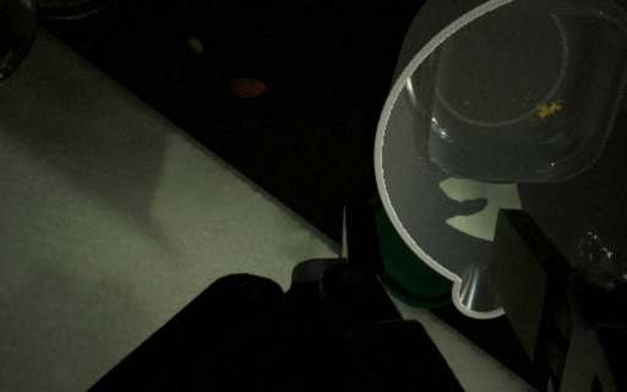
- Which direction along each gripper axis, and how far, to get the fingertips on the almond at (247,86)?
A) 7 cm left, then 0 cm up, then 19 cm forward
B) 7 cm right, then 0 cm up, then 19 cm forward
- A)
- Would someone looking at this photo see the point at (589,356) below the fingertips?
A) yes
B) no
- A)
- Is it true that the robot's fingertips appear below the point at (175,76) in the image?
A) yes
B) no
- A)
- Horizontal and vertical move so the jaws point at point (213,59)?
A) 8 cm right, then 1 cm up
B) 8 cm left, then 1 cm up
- B)
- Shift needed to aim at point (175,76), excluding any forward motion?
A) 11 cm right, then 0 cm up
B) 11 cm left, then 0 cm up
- B)
